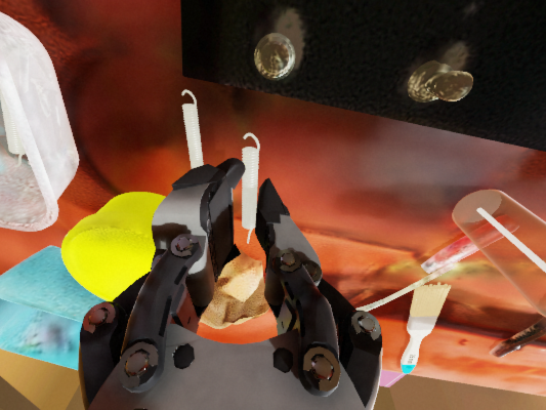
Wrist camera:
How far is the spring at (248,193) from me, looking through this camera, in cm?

12.5 cm

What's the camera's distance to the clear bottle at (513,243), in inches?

5.3 in

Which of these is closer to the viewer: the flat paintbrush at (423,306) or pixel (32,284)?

pixel (32,284)

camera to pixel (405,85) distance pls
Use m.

0.108 m

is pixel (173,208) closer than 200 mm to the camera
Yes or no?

yes

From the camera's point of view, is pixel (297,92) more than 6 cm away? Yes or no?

yes

